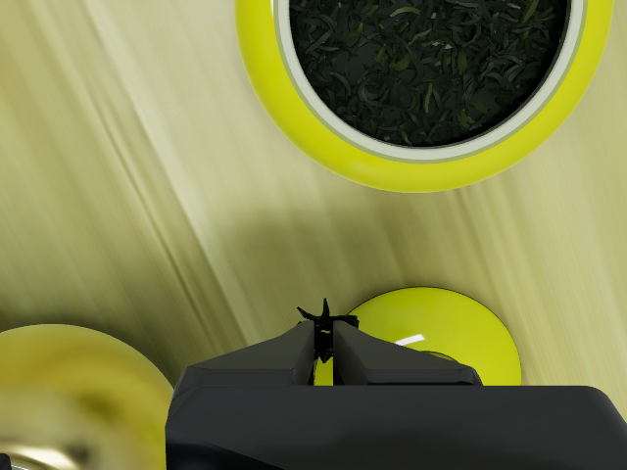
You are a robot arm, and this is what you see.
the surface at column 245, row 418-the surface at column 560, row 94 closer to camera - The surface at column 245, row 418.
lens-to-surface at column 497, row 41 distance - 242 millimeters.
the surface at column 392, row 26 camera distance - 241 millimeters.
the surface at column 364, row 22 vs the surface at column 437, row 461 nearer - The surface at column 437, row 461.
